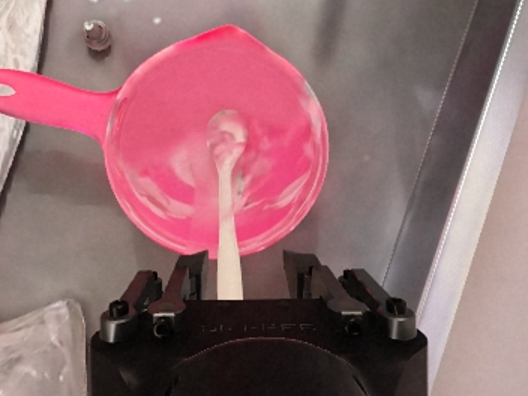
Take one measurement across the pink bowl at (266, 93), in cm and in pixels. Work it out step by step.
Real size: about 15.5 cm
Edges: (111, 183), (233, 25)
Apparent size = sqrt((233 - 111)^2 + (183 - 25)^2) = 200 px
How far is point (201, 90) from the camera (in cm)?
36.9
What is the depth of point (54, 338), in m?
0.327
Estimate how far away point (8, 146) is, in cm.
36.0
